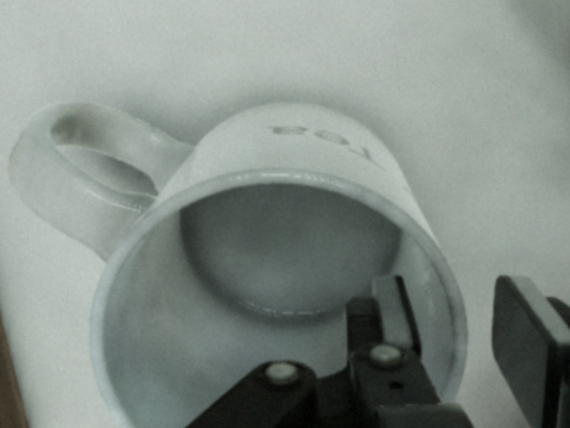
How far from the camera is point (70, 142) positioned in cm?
20.6

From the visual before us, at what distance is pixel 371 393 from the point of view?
0.111 m

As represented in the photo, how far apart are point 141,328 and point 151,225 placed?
0.157 ft

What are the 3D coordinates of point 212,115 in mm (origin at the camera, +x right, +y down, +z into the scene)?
(-24, -33, 234)

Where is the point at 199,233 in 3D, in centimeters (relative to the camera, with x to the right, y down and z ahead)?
(-2.9, 0.7, 24.1)

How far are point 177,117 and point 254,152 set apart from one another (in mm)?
86

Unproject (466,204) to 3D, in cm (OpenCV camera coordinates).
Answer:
(6.3, -0.3, 23.9)

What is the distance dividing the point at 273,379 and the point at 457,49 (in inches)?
5.88

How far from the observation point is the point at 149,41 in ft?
0.748

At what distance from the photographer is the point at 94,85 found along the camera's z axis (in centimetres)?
23.3

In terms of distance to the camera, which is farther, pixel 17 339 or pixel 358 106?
pixel 17 339

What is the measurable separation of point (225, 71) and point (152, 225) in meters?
0.100

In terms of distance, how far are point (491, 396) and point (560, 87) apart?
4.62 inches

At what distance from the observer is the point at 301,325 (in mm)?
245

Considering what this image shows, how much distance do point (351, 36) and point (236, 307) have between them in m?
0.101

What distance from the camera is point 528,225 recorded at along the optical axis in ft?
0.789

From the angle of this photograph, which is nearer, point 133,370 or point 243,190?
point 133,370

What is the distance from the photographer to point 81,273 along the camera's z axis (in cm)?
25.3

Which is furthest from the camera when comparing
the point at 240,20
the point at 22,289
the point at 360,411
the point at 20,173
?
the point at 22,289

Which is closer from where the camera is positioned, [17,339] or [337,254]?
[337,254]

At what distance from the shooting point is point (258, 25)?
0.738 ft

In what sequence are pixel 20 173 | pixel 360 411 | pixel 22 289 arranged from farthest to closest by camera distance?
pixel 22 289 > pixel 20 173 > pixel 360 411

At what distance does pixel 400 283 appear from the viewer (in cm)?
15.6
